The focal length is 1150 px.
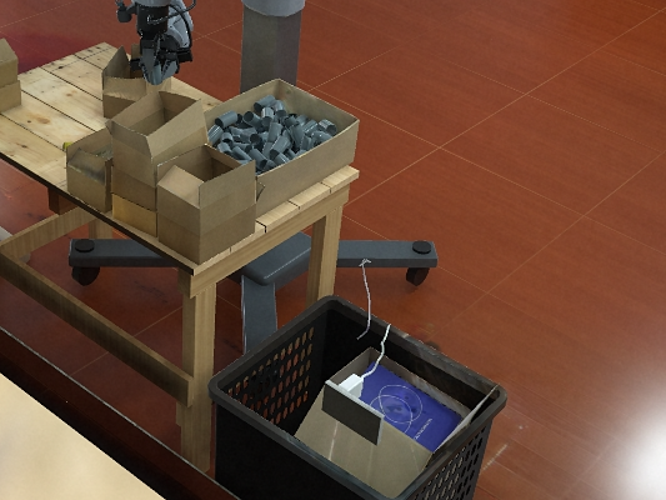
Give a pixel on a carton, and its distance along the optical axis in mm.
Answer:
(214, 241), 2333 mm

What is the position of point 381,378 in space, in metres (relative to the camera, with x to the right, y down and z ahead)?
(0.114, 0.300, 2.694)

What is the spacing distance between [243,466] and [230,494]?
8.6 centimetres

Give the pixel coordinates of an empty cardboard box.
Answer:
(219, 185)

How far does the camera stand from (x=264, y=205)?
2478 millimetres

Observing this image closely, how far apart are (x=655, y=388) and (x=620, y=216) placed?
83.8 cm

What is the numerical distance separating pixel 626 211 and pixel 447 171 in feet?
2.01

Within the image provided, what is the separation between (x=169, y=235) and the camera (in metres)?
2.35

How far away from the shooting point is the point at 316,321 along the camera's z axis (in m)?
2.76

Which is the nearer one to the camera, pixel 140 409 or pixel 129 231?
pixel 129 231

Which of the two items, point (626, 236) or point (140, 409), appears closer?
point (140, 409)

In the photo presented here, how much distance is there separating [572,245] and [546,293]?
0.29m

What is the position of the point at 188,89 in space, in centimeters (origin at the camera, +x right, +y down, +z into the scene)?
(-37.0, -41.0, 291.9)

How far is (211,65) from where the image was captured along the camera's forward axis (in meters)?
4.45

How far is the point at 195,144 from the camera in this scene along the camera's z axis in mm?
2387

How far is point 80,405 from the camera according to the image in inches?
113.32

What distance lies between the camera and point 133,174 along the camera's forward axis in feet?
7.68

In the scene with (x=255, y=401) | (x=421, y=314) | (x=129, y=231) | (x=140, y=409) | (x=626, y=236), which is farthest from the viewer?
(x=626, y=236)

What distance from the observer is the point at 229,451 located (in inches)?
101.18
